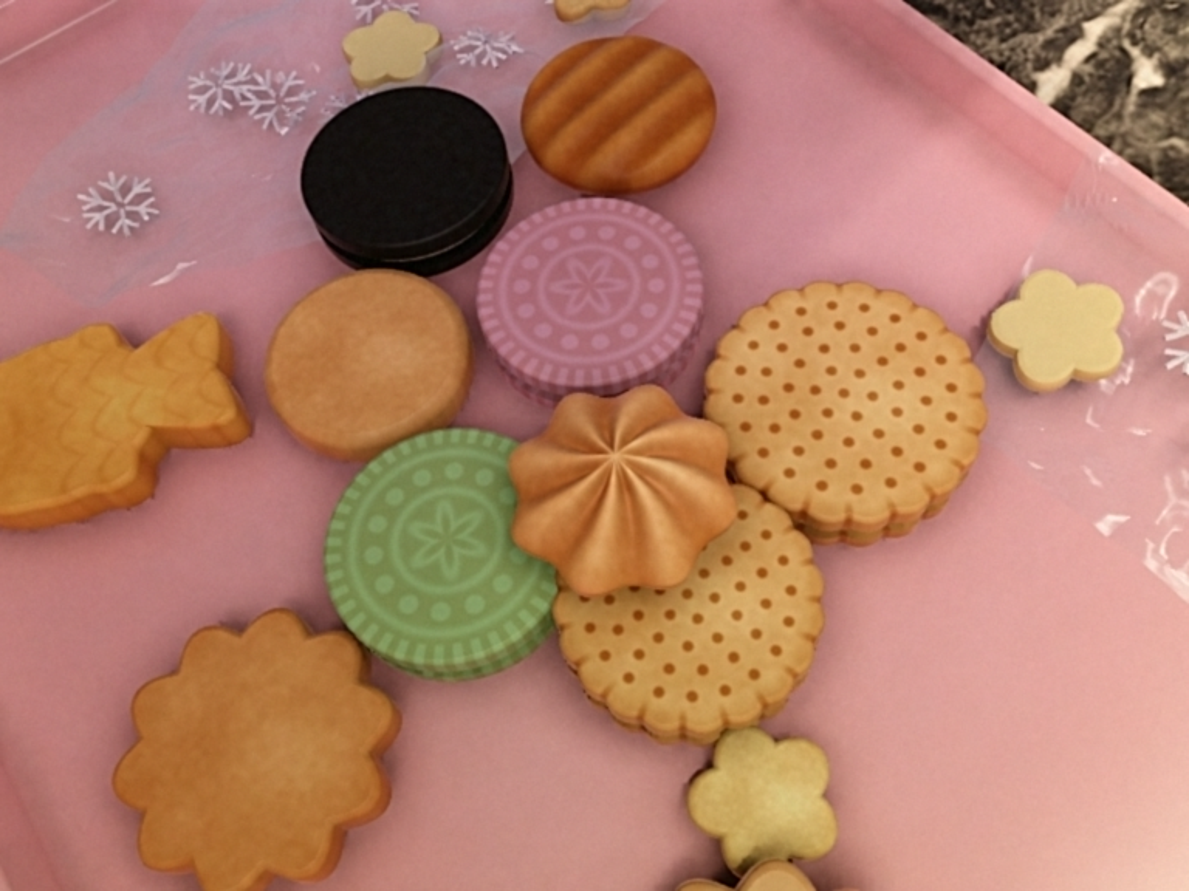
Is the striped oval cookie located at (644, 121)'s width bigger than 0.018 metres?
Yes
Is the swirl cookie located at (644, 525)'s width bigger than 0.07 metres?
No
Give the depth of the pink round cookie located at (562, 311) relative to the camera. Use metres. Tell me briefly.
About 0.187 metres.
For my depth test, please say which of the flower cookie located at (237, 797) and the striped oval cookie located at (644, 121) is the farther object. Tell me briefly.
The striped oval cookie is further.
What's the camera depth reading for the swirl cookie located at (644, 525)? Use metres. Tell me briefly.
Looks like 0.156 metres.
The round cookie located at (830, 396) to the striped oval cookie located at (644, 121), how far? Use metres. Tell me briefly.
Approximately 0.070 metres.
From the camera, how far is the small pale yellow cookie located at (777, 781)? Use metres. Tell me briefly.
0.154 metres from the camera.
